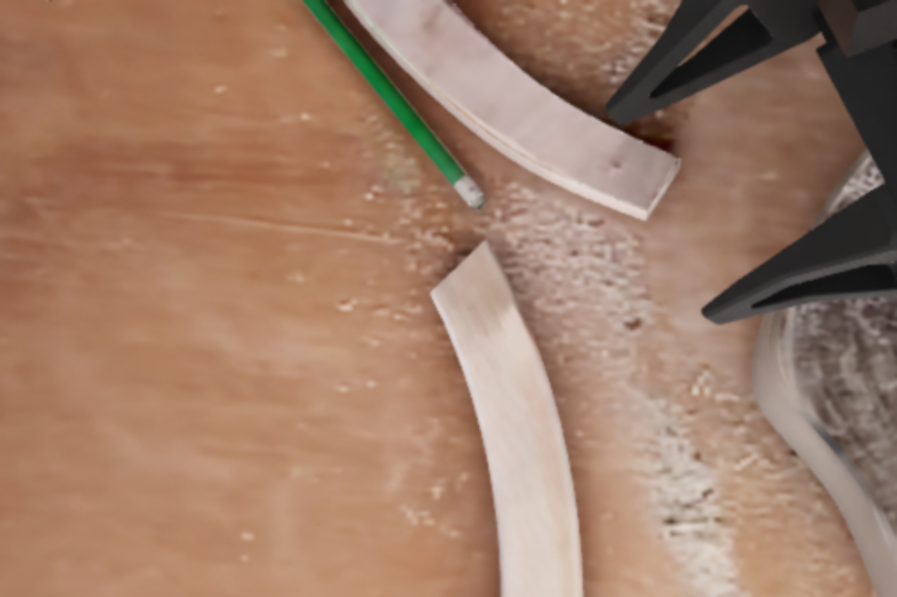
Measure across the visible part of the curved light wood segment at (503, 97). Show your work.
Physical size ≈ 3.3 cm
Edges: (477, 135), (522, 71)
Size in the image = √((522 − 477)² + (135 − 71)²) = 78 px
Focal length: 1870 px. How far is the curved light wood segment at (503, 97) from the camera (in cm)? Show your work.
Distance from the camera = focal length × physical size / size in the image = 1870 × 3.3 / 78 = 79.1 cm
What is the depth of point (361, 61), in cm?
81.8
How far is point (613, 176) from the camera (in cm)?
79.7
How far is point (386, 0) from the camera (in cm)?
81.2
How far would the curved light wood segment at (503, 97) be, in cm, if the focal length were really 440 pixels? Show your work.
Distance from the camera = focal length × physical size / size in the image = 440 × 3.3 / 78 = 18.6 cm
